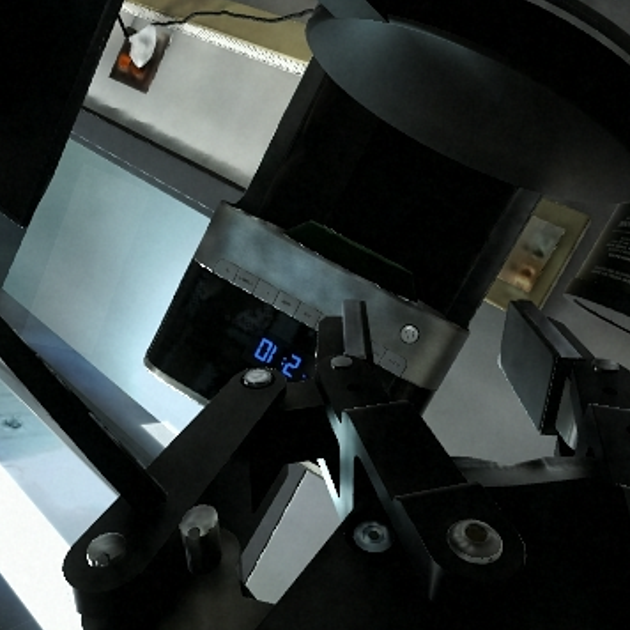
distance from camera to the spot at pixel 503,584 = 62 millimetres
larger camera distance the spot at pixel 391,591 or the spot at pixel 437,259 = the spot at pixel 437,259
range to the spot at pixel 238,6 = 859 millimetres
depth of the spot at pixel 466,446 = 609 millimetres
